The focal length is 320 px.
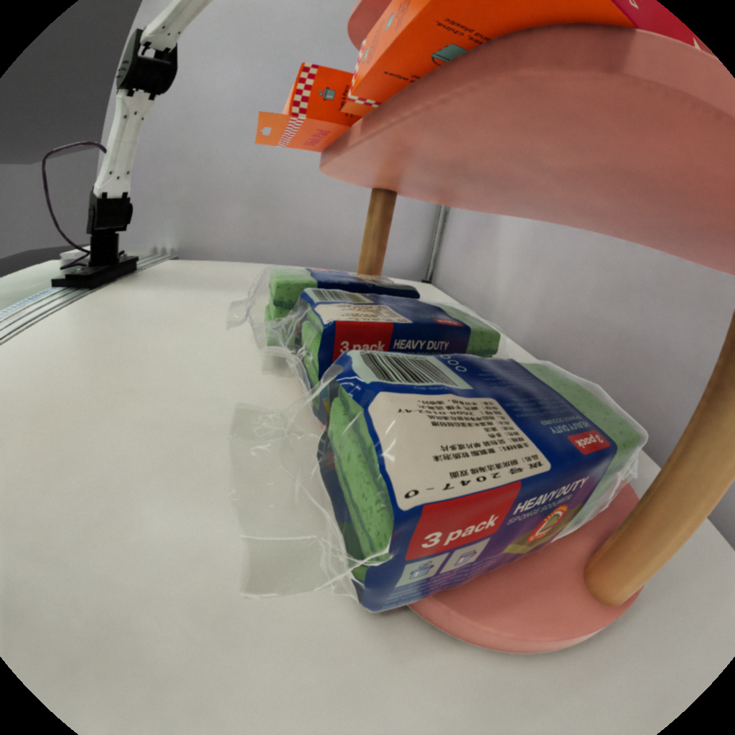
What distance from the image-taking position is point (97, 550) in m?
0.089

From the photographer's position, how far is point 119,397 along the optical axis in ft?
0.614

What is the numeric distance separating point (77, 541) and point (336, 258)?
84.0 cm

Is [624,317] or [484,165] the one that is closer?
[484,165]

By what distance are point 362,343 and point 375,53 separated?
137 mm

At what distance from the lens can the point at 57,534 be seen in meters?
0.085

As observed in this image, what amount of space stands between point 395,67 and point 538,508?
15.9 centimetres

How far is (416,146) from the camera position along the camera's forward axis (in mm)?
134

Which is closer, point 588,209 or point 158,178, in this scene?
point 588,209

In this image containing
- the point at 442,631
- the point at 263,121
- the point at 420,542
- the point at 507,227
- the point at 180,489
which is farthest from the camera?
the point at 507,227

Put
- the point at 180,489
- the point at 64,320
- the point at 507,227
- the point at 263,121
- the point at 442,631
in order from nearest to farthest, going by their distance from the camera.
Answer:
the point at 442,631
the point at 180,489
the point at 263,121
the point at 64,320
the point at 507,227

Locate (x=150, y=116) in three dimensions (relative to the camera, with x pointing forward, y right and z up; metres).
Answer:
(0.549, -0.597, 0.690)

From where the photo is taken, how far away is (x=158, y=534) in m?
0.110

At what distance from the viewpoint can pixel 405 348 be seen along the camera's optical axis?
0.178m

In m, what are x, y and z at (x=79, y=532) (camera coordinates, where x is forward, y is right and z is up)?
(0.092, -0.133, -0.076)

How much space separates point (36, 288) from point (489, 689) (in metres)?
0.782

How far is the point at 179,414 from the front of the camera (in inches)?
7.42

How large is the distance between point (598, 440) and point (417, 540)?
7.6 cm

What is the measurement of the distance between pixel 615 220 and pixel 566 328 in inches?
10.80

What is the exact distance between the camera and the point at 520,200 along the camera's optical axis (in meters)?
0.193

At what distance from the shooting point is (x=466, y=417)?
90mm

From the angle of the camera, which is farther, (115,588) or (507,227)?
(507,227)

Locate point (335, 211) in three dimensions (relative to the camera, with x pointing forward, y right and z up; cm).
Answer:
(78.0, -8.4, 41.2)
